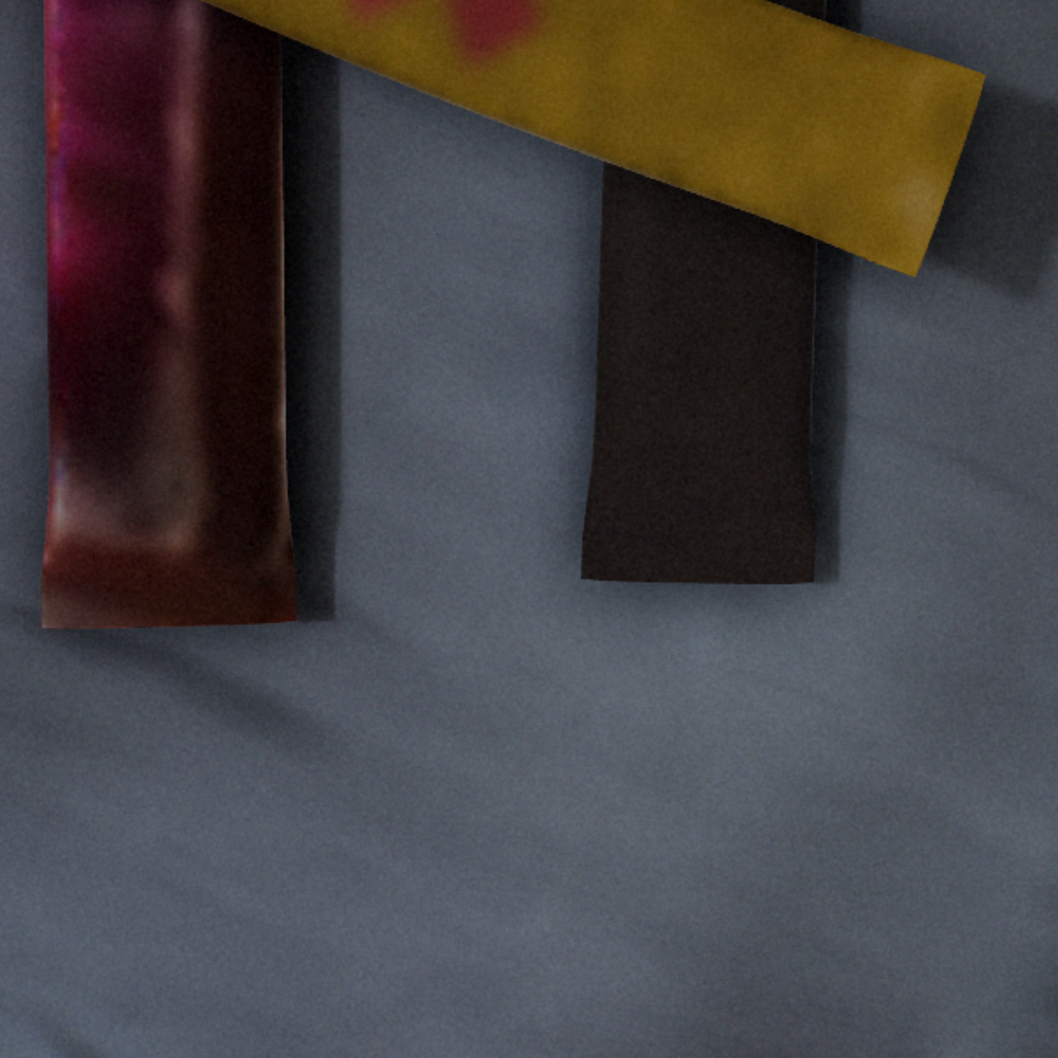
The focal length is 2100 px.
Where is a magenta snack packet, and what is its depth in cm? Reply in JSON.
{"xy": [160, 71], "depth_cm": 19.1}
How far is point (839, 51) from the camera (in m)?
0.18
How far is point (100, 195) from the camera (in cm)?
19.1
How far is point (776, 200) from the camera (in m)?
0.18
